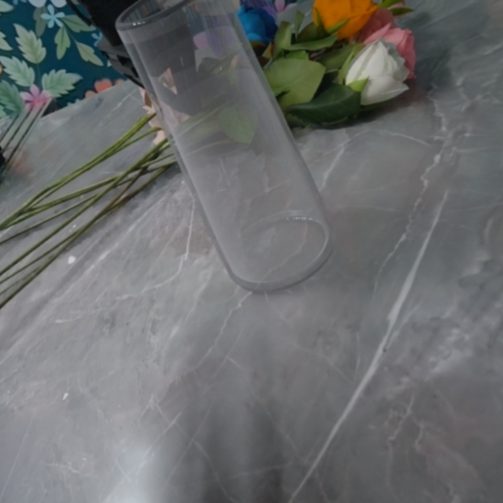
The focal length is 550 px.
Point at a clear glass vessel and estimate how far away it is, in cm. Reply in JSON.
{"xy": [190, 41], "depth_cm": 28.6}
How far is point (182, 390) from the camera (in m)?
0.355
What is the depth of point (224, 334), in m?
0.377
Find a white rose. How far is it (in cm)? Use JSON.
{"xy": [365, 82], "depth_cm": 47.7}
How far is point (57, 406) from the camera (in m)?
0.393
